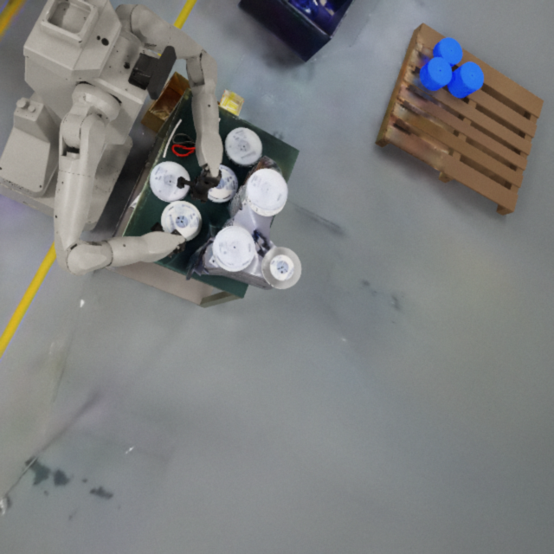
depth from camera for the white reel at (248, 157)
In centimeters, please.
293 centimeters
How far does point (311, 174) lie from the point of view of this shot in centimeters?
387 centimeters
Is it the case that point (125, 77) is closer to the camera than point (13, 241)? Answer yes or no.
yes
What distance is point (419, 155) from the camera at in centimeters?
405 centimeters
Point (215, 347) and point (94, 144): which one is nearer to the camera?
point (94, 144)
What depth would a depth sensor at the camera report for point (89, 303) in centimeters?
330 centimeters
